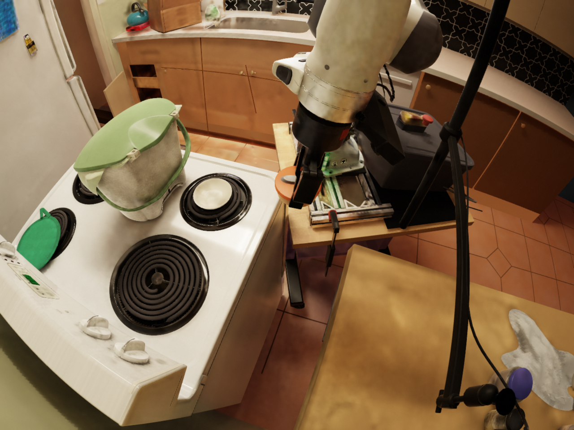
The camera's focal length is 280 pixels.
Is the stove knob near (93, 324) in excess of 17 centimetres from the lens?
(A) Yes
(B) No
A
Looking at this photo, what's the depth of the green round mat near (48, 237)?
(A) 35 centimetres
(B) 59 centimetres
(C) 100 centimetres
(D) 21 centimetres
B
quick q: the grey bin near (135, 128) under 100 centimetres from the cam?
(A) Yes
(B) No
A
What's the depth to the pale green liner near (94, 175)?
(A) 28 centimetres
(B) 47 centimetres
B
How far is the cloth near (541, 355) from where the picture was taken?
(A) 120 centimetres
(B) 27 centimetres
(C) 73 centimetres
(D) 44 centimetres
D
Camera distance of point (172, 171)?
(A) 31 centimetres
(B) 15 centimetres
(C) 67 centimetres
C
